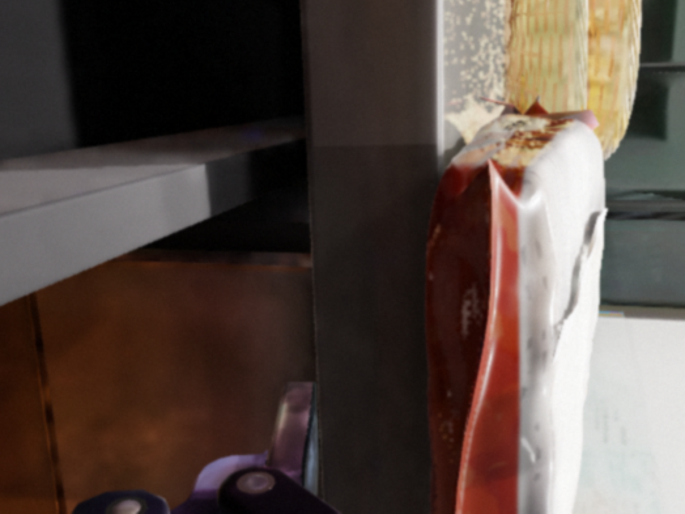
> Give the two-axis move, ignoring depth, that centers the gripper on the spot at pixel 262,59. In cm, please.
left by 8.9 cm, up by 7.8 cm
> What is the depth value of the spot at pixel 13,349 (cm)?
approx. 27.0 cm
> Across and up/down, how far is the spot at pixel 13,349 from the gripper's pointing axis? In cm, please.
left by 16.4 cm, down by 2.9 cm
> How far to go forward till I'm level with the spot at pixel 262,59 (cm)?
approx. 26.7 cm
